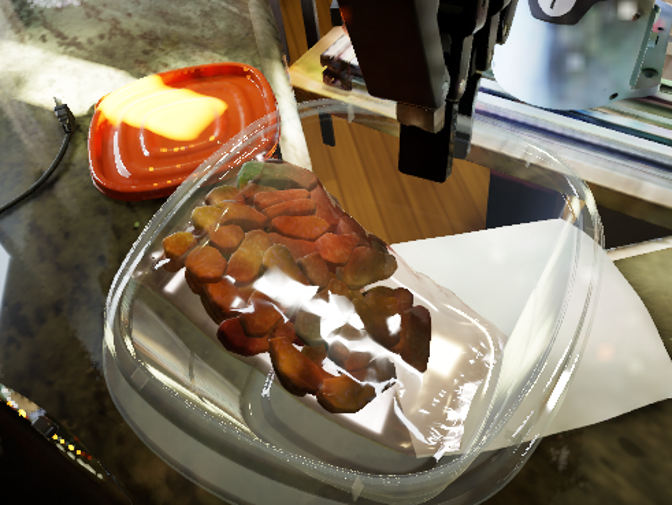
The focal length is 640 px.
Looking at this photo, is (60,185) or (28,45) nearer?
(60,185)

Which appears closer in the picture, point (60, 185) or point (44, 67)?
point (60, 185)

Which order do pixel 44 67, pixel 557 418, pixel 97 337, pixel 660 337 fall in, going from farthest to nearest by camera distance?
pixel 44 67 → pixel 97 337 → pixel 660 337 → pixel 557 418

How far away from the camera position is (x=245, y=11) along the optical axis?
666 mm

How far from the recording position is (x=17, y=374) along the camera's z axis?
0.403m

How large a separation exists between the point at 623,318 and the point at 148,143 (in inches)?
15.03

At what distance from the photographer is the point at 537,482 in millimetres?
325

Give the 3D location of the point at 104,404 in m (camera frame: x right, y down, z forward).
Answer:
(-0.137, 0.090, 0.382)

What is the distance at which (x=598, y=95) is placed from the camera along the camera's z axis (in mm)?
613

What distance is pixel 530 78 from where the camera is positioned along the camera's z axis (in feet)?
2.037

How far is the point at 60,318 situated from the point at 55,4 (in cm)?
45.5

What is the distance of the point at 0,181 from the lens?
0.528 m

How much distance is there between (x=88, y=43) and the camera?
65.9 centimetres

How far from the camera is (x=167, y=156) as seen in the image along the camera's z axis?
0.521 m

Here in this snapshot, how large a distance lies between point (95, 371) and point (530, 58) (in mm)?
471

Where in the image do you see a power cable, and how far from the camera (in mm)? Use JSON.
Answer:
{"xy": [69, 119], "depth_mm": 553}

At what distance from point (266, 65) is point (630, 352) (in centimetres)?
40.2

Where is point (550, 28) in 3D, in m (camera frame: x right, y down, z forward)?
(0.194, -0.202, 0.578)
